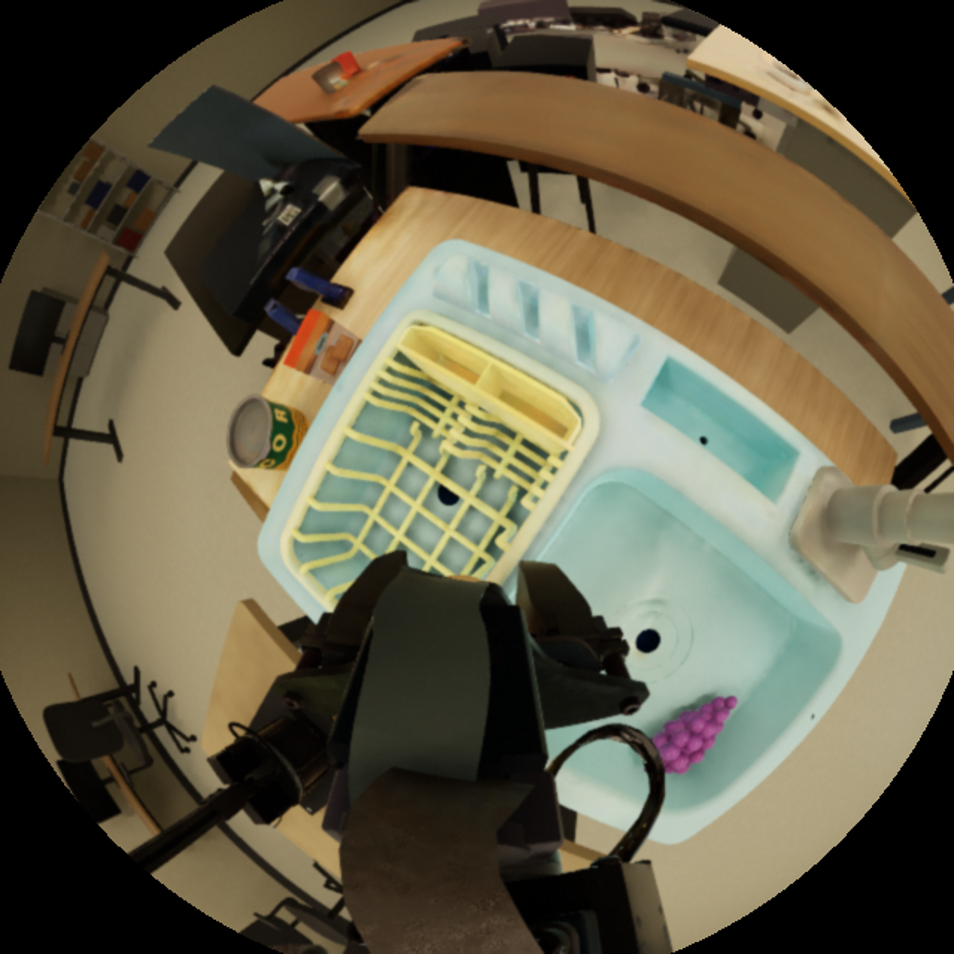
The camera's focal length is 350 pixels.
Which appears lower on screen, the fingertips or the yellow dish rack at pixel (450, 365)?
the fingertips

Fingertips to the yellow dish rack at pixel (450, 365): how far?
14.3cm

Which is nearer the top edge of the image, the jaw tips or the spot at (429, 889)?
the jaw tips

